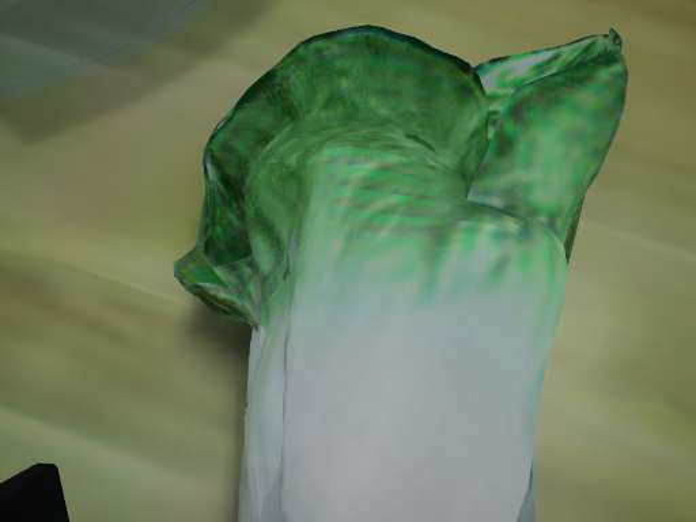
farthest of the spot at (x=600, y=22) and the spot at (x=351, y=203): The spot at (x=600, y=22).
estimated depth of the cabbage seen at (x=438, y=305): 0.161m.
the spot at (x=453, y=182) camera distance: 0.175m.
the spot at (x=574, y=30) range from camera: 0.289m.
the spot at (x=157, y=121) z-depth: 0.272m.
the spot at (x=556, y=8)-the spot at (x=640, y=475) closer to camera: The spot at (x=640, y=475).
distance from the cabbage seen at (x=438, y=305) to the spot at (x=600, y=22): 0.186m.
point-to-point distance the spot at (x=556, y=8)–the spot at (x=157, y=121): 0.167m.
